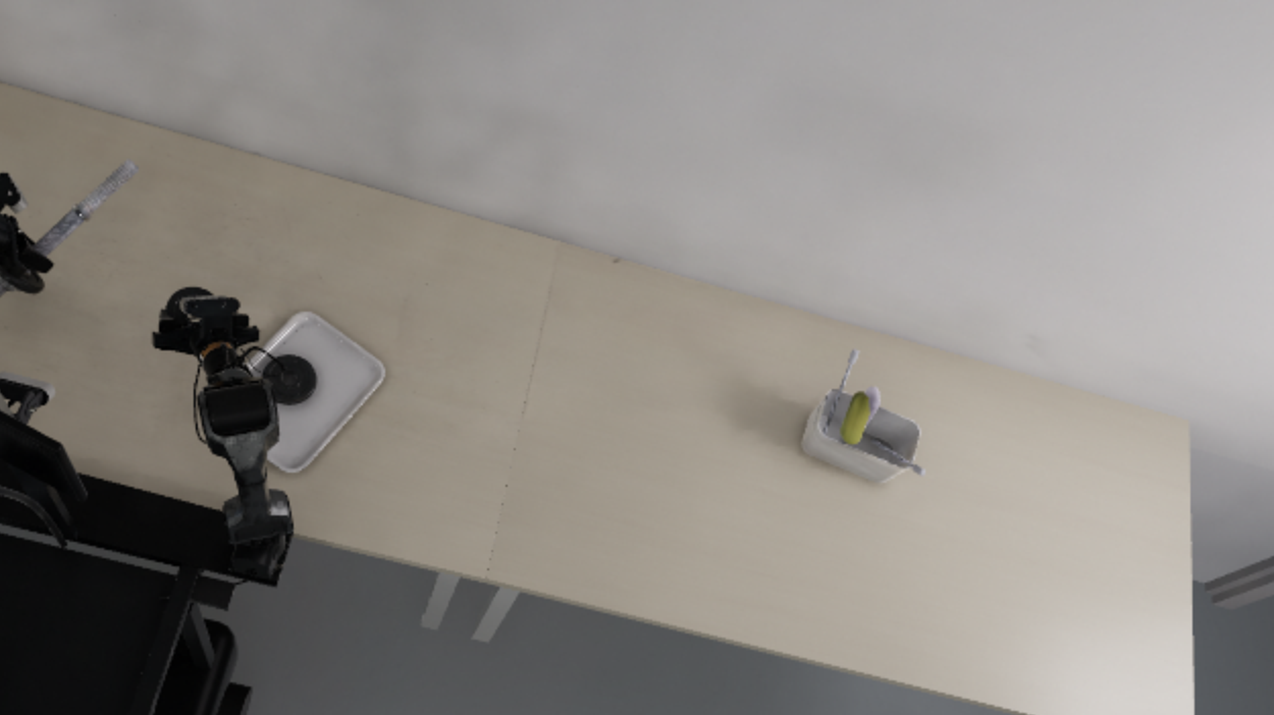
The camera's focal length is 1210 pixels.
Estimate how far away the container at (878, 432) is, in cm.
224.9
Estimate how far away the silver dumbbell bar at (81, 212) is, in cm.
189.9
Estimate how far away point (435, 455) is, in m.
2.12
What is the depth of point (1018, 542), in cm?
231.9
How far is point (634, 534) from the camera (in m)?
2.15
